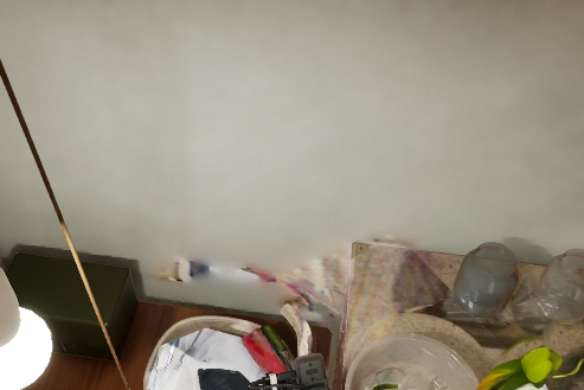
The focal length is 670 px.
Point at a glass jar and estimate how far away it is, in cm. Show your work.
Location: (493, 289)
Edges: (470, 312), (503, 245)
Size in pixels = √((503 - 470)² + (312 - 245)²) = 75 px
True size ≈ 14.0 cm
Distance from the camera = focal length × true size / size in pixels = 670 × 14.0 / 75 = 125.1 cm
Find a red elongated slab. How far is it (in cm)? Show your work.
Location: (263, 358)
Edges: (254, 362), (282, 343)
Size in pixels = √((282 - 254)² + (362 - 343)²) = 34 px
True size ≈ 6.3 cm
Distance from the camera = focal length × true size / size in pixels = 670 × 6.3 / 34 = 124.1 cm
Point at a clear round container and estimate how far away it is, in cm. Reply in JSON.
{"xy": [412, 364], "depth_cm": 116.6}
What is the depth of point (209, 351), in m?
1.27
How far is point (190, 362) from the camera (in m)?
1.26
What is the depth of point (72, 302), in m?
1.28
